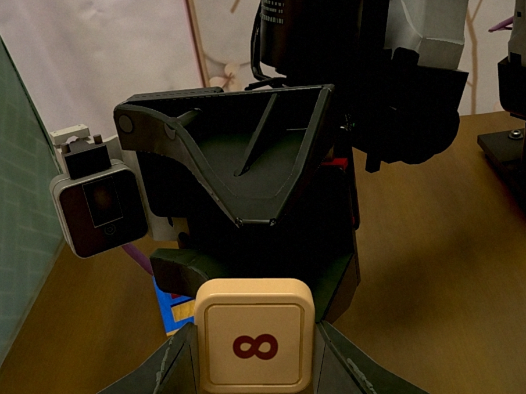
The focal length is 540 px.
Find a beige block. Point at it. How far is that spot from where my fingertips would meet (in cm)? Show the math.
Where the fingertips would meet: at (255, 315), depth ≈ 12.7 cm
Beige block: at (271, 342), depth ≈ 12.7 cm
Forward = object depth − fingertip depth = 12.7 − 12.7 = 0.0 cm
Right of the fingertips ≈ 0.4 cm
Down from the fingertips ≈ 0.6 cm
Straight-line distance = √(forward² + right² + down²) = √(0.0² + 0.4² + 0.6²) = 0.7 cm
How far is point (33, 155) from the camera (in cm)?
60.4
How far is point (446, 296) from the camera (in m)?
0.46
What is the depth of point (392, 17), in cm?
33.1
